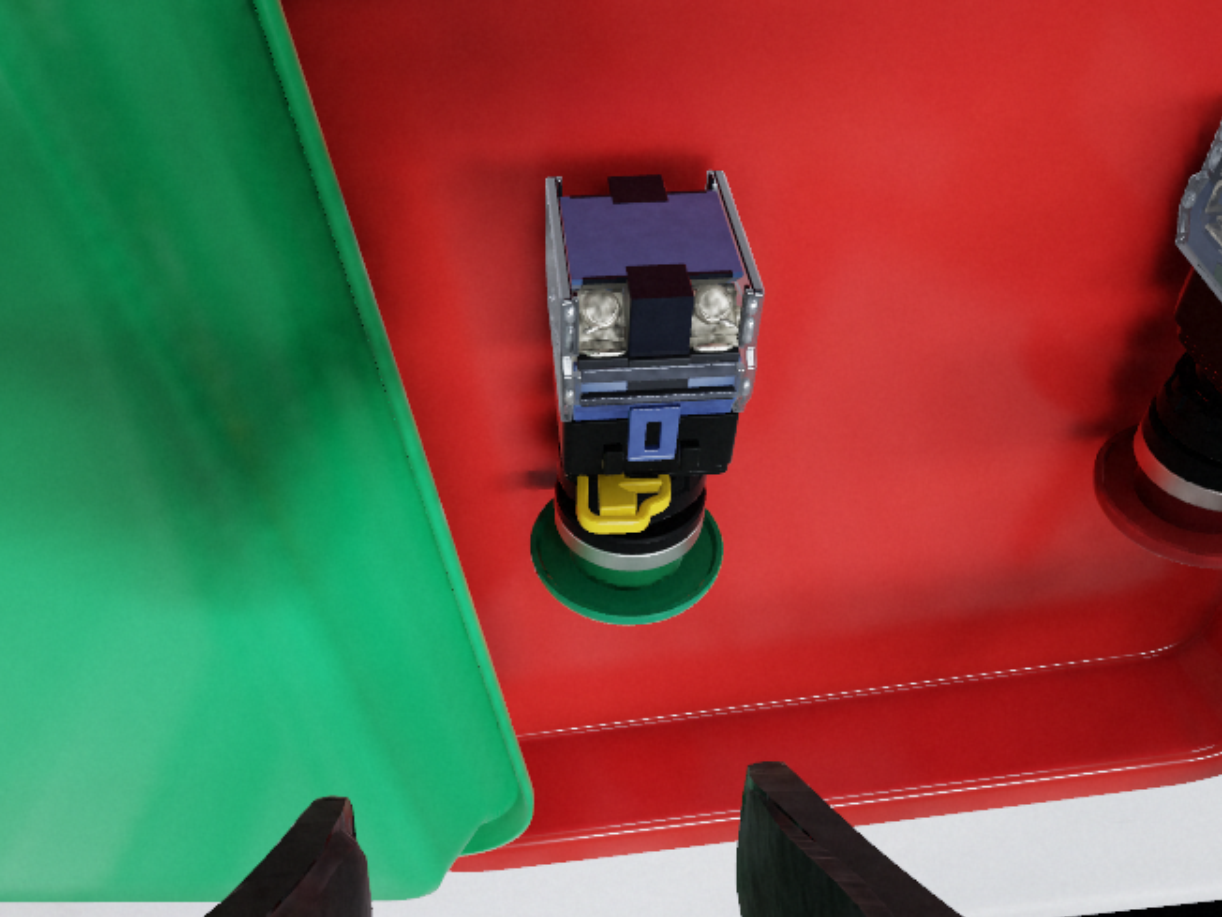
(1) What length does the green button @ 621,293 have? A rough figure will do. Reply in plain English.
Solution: That's around 0.08m.
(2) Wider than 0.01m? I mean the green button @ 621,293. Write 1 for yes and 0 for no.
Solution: 1
